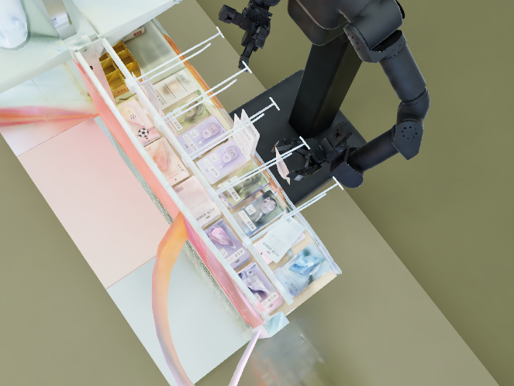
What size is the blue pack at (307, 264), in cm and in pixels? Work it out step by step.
Real size: about 15.8 cm
Endpoints: (283, 285), (321, 254)
Apparent size = sqrt((321 - 283)^2 + (285 - 254)^2) = 49 px
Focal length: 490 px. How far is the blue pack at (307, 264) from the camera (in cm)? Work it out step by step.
Distance from the camera = focal length * real size / apparent size = 490 * 15.8 / 49 = 158.0 cm
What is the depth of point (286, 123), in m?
2.515
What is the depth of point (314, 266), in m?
1.581
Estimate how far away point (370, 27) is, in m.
1.225
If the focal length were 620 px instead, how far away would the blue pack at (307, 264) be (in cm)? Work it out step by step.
Distance from the camera = focal length * real size / apparent size = 620 * 15.8 / 49 = 199.9 cm
